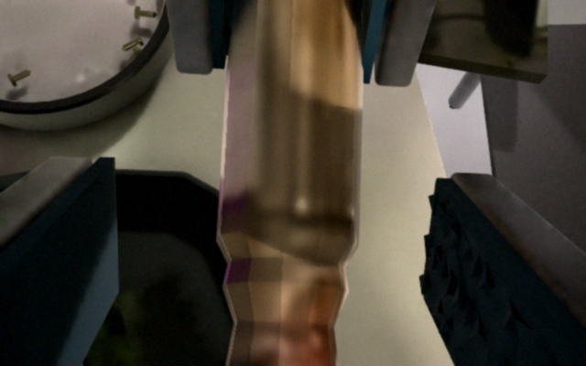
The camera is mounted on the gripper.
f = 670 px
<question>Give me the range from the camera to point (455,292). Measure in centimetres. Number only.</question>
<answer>7.8</answer>
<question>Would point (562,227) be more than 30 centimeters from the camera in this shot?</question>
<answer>Yes</answer>
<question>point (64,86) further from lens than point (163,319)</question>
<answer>Yes</answer>
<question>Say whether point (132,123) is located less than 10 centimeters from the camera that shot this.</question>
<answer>No</answer>
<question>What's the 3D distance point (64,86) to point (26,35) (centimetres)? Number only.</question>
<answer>2.1</answer>
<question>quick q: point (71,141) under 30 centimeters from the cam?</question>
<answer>Yes</answer>
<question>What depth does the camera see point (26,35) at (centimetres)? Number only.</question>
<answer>21.2</answer>
